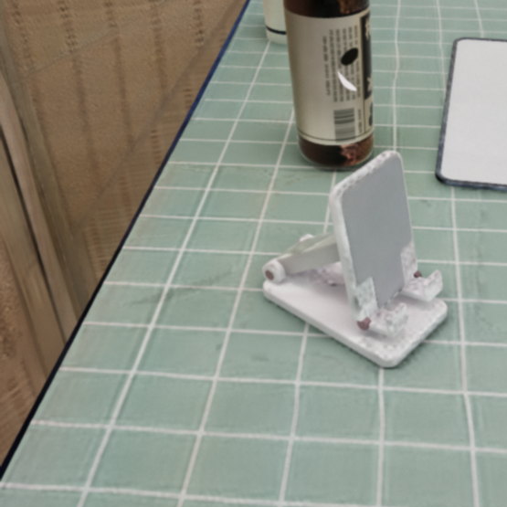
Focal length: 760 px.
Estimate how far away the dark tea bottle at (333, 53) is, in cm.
55.9
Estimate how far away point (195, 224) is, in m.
0.539
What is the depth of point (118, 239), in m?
1.332
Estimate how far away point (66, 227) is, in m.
1.278
